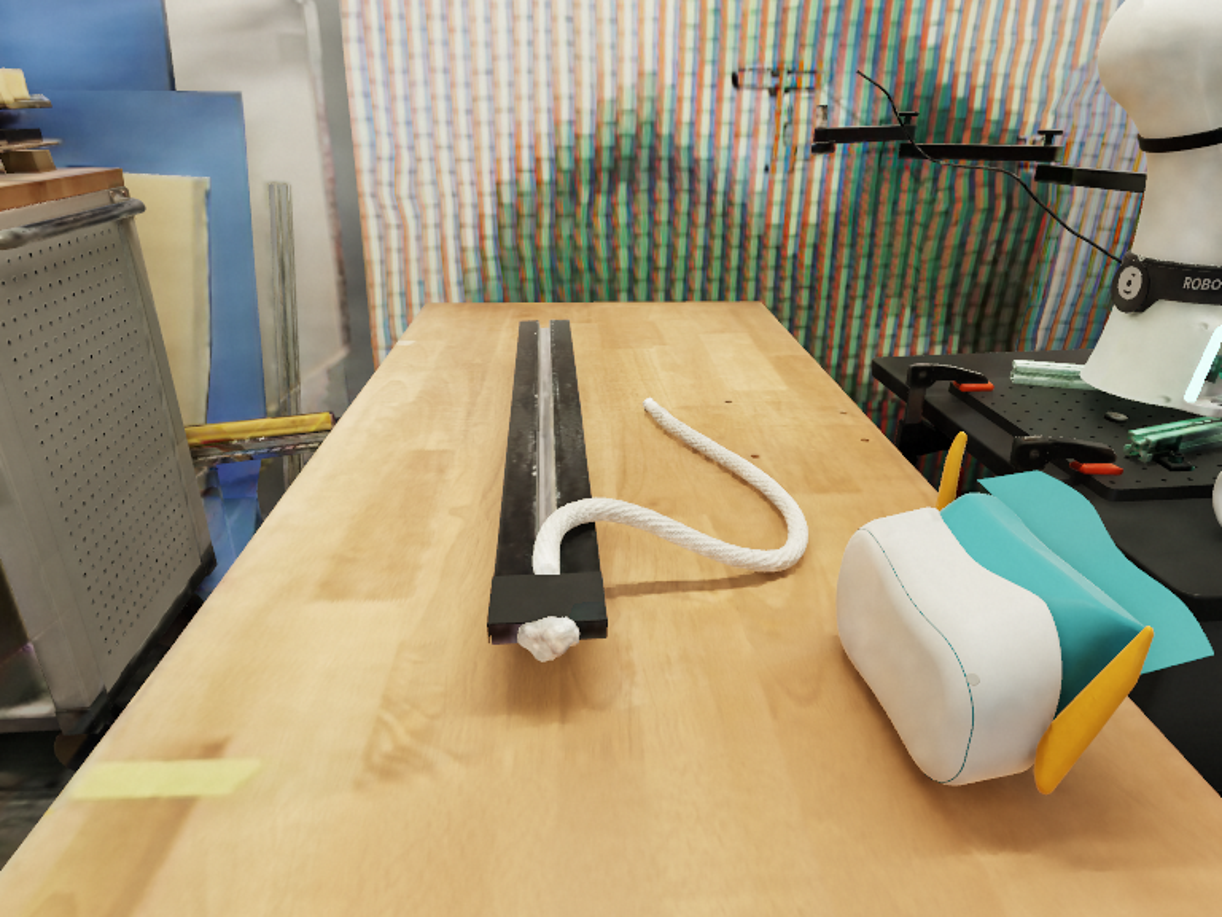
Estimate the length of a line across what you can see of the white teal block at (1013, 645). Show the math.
Physical size: about 15.3 cm
Opposite edges: (894, 516), (1097, 735)
Size in the image = sqrt((1097 - 894)^2 + (735 - 516)^2) = 299 px
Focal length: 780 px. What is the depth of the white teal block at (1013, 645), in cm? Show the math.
Distance from the camera = focal length * physical size / size in the image = 780 * 15.3 / 299 = 39.9 cm
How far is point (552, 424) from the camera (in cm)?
74.6
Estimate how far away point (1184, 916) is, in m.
0.346
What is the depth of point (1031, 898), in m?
0.353
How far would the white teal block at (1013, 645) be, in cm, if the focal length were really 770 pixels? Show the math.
Distance from the camera = focal length * physical size / size in the image = 770 * 15.3 / 299 = 39.4 cm
